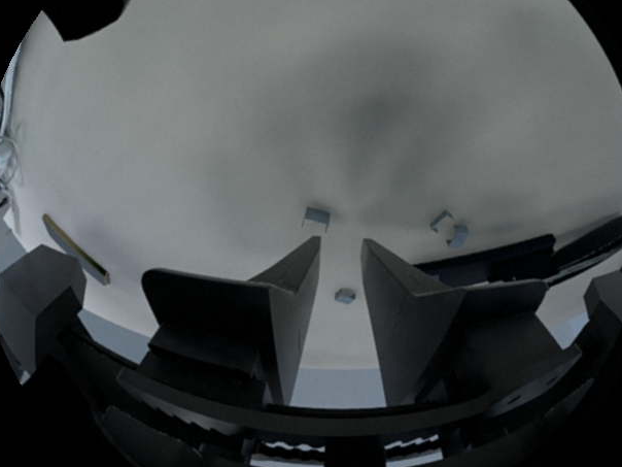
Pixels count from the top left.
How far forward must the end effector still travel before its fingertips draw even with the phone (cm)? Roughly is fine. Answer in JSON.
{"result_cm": 7}
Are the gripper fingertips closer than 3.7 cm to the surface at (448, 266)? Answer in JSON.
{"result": false}
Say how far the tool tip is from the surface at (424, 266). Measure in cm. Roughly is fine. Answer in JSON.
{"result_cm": 6}
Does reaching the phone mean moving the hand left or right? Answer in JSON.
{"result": "left"}
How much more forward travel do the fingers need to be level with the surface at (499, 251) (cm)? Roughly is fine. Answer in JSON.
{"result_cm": 1}
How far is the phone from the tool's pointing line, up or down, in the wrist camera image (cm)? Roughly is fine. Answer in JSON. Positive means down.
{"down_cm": 9}
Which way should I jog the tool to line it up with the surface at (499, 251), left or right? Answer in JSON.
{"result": "right"}
